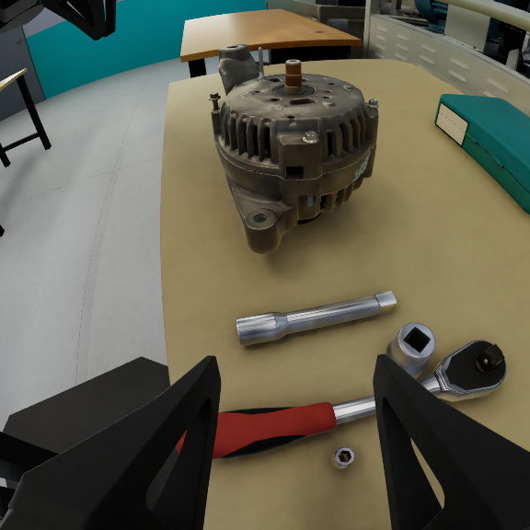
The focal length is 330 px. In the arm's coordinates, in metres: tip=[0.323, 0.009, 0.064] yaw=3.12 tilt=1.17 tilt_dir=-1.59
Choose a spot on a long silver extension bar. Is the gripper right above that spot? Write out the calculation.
Long silver extension bar: at (286, 323)
Spot straight below the gripper: (298, 424)
Error right in the image ≈ -0.009 m
Error up in the image ≈ 0.074 m
Image right, in the arm's axes = (cos(yaw), sin(yaw)) = (cos(3.12), sin(3.12)) = (-1.000, 0.022)
Image up, in the arm's axes = (-sin(yaw), cos(yaw)) = (-0.022, -1.000)
Move = error right × image right + error up × image up = -0.009 × (-1.000, 0.022) + 0.074 × (-0.022, -1.000) = (0.007, -0.074) m
New position = tip + move = (0.323, 0.009) + (0.007, -0.074) = (0.330, -0.065) m
Length of the move = √(0.007² + (-0.074)²) = 0.074 m
Lined up (within 0.02 m)? 0.074 ≥ 0.02, so no
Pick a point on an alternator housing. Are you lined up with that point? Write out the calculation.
Alternator housing: at (328, 104)
Spot straight below the gripper: (298, 424)
Error right in the image ≈ 0.023 m
Error up in the image ≈ 0.190 m
Image right, in the arm's axes = (cos(yaw), sin(yaw)) = (cos(3.12), sin(3.12)) = (-1.000, 0.022)
Image up, in the arm's axes = (-sin(yaw), cos(yaw)) = (-0.022, -1.000)
Move = error right × image right + error up × image up = 0.023 × (-1.000, 0.022) + 0.190 × (-0.022, -1.000) = (-0.027, -0.189) m
New position = tip + move = (0.323, 0.009) + (-0.027, -0.189) = (0.296, -0.180) m
Length of the move = √((-0.027)² + (-0.189)²) = 0.191 m
Lined up (within 0.02 m)? 0.191 ≥ 0.02, so no
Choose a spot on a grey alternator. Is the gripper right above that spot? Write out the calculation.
Grey alternator: at (277, 213)
Spot straight below the gripper: (298, 424)
Error right in the image ≈ -0.016 m
Error up in the image ≈ 0.146 m
Image right, in the arm's axes = (cos(yaw), sin(yaw)) = (cos(3.12), sin(3.12)) = (-1.000, 0.022)
Image up, in the arm's axes = (-sin(yaw), cos(yaw)) = (-0.022, -1.000)
Move = error right × image right + error up × image up = -0.016 × (-1.000, 0.022) + 0.146 × (-0.022, -1.000) = (0.013, -0.146) m
New position = tip + move = (0.323, 0.009) + (0.013, -0.146) = (0.336, -0.137) m
Length of the move = √(0.013² + (-0.146)²) = 0.147 m
Lined up (within 0.02 m)? 0.147 ≥ 0.02, so no
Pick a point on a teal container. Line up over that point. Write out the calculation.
Teal container: at (499, 145)
Spot straight below the gripper: (298, 424)
Error right in the image ≈ 0.262 m
Error up in the image ≈ 0.302 m
Image right, in the arm's axes = (cos(yaw), sin(yaw)) = (cos(3.12), sin(3.12)) = (-1.000, 0.022)
Image up, in the arm's axes = (-sin(yaw), cos(yaw)) = (-0.022, -1.000)
Move = error right × image right + error up × image up = 0.262 × (-1.000, 0.022) + 0.302 × (-0.022, -1.000) = (-0.269, -0.296) m
New position = tip + move = (0.323, 0.009) + (-0.269, -0.296) = (0.054, -0.287) m
Length of the move = √((-0.269)² + (-0.296)²) = 0.400 m
Lined up before moving (within 0.02 m)? 0.400 ≥ 0.02, so no
